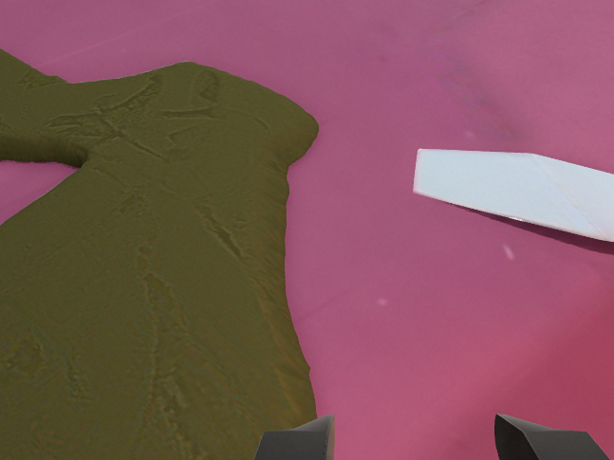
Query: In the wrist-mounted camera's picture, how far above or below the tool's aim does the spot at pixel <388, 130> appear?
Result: up 7.4 cm
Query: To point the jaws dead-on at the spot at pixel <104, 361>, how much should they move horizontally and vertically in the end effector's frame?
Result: left 11.6 cm / down 2.2 cm
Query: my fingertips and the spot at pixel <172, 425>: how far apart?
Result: 14.9 cm
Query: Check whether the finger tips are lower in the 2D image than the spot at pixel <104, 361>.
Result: yes
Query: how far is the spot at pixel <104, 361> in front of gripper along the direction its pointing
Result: 13.9 cm
